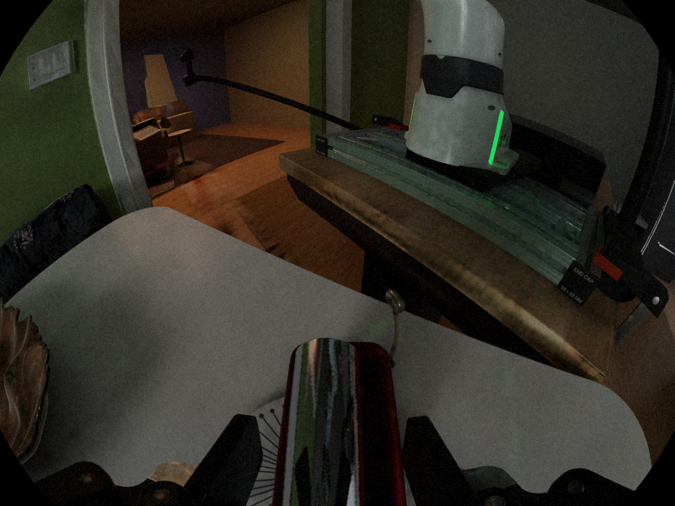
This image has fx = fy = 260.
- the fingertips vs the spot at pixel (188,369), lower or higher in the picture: lower
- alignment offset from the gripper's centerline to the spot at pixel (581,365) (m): 0.22 right and 0.04 down
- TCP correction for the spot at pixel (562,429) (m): 0.16 right and 0.06 down
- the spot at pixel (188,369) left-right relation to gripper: left
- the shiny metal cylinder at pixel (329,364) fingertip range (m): 0.03
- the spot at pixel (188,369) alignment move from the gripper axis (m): 0.11 left and 0.02 down
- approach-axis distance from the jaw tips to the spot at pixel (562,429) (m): 0.03
